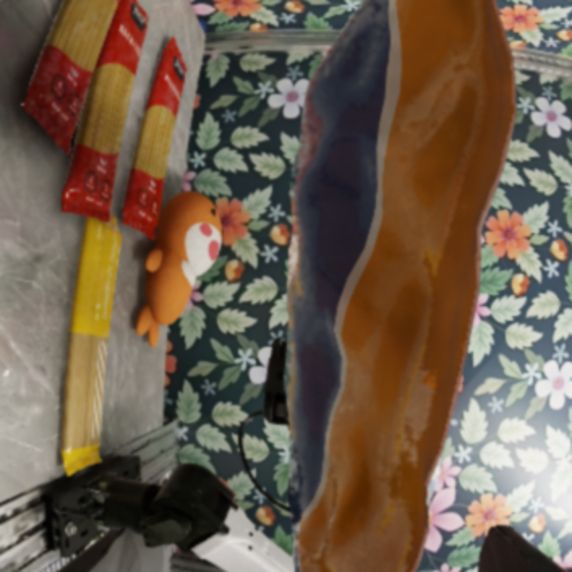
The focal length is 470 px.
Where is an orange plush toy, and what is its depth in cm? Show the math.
Position in the image: (187, 248)
Endpoints: (150, 346), (203, 194)
Size in pixels = √((203 − 150)² + (346 − 194)²) = 161 px
Actual size ≈ 23.3 cm
Depth = focal length × actual size ÷ size in pixels = 470 × 23.3 ÷ 161 = 68.0 cm
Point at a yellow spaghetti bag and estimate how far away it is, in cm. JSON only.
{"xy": [89, 428], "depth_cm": 47.5}
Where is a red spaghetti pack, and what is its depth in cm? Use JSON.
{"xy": [54, 76], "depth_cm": 34.7}
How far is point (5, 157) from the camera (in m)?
0.333
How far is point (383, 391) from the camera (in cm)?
7.6
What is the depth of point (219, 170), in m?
0.834
